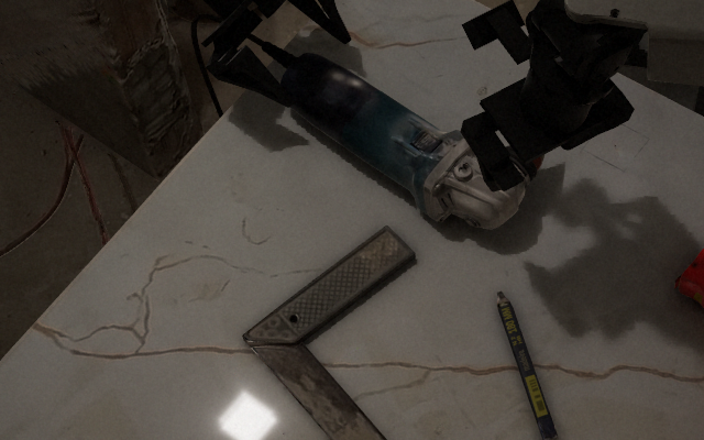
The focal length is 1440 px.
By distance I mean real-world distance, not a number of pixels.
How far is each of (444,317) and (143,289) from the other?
28.2cm

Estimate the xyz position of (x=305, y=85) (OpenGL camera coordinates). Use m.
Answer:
(-0.045, 0.129, -1.372)

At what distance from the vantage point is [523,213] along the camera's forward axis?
4.407 feet

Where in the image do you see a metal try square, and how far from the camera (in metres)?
(338, 287), 1.309 metres

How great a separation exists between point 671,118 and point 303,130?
358 millimetres

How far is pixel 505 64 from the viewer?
143.3 centimetres

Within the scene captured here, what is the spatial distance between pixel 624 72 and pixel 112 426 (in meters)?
1.180

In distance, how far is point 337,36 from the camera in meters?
1.412

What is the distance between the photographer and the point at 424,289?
131.2cm

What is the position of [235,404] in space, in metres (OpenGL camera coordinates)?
(-0.103, -0.163, -1.271)

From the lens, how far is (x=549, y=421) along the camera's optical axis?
1227 mm

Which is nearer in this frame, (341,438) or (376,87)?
(341,438)

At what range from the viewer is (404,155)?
1318 millimetres

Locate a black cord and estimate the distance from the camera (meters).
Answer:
(206, 80), 1.654 meters

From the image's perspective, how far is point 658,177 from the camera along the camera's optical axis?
1350mm

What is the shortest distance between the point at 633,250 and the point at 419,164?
0.211 m

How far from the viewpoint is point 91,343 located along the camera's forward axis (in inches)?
51.74

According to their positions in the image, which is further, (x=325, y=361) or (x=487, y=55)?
(x=487, y=55)
